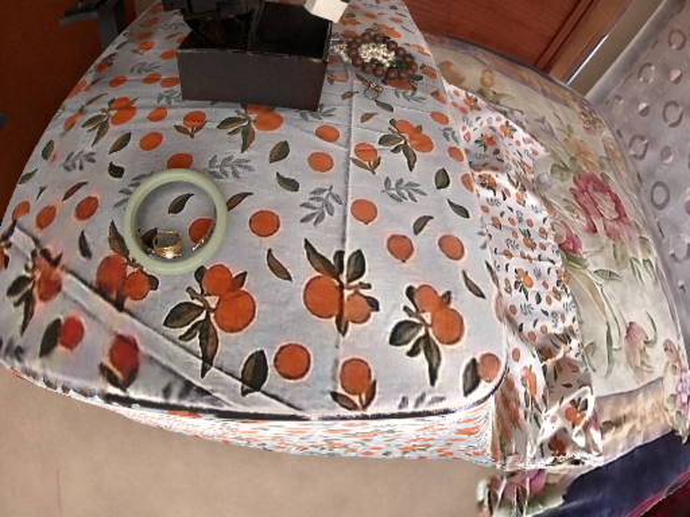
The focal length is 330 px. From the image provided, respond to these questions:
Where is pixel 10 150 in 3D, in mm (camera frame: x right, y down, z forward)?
(-731, -237, 431)

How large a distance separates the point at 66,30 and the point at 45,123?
260 mm

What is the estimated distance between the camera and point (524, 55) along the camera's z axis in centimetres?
108.1

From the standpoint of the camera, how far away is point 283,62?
23.8cm

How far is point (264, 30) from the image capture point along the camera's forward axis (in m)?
0.316

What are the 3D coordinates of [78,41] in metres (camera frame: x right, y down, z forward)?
(-0.735, -0.601, 0.564)

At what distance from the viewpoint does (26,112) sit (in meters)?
0.454

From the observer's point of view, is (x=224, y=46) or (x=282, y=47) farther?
(x=282, y=47)

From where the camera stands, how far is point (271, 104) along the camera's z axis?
0.911 ft

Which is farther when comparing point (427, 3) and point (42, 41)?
point (427, 3)

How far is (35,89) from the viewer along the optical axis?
463 mm

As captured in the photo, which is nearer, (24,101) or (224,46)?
(224,46)

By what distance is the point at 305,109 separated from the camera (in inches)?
11.22

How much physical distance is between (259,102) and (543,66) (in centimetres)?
144.4

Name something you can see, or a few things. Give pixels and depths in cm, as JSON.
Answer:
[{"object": "brown wooden bead bracelet", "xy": [410, 69], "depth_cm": 34.2}, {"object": "green jade bangle", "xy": [220, 236], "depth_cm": 20.2}]

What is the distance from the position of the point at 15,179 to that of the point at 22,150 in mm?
71

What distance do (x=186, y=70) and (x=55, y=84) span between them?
0.728 meters

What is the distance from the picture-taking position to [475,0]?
89.2cm
